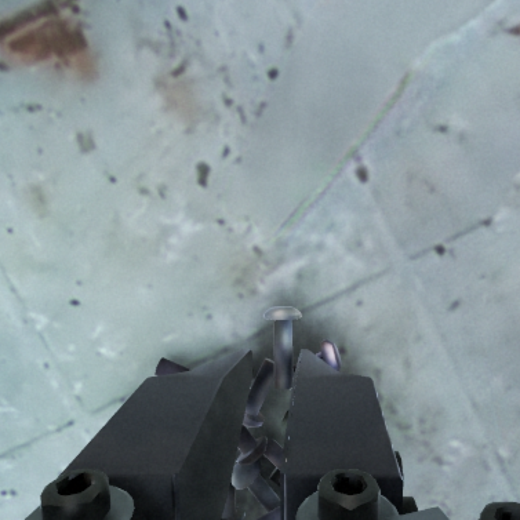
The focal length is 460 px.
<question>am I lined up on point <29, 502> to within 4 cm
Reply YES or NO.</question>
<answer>NO</answer>
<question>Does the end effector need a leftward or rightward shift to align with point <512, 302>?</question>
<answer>right</answer>
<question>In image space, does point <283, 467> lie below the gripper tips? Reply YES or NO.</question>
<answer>YES</answer>
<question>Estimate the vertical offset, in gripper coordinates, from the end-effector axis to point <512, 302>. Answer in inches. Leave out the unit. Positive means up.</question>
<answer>+0.4</answer>
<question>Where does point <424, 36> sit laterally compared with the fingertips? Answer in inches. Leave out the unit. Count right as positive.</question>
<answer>+1.4</answer>
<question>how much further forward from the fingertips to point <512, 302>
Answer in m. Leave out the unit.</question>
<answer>0.013</answer>
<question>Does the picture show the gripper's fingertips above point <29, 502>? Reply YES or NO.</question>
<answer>YES</answer>
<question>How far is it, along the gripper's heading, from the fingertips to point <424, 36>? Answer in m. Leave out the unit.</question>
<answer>0.012</answer>
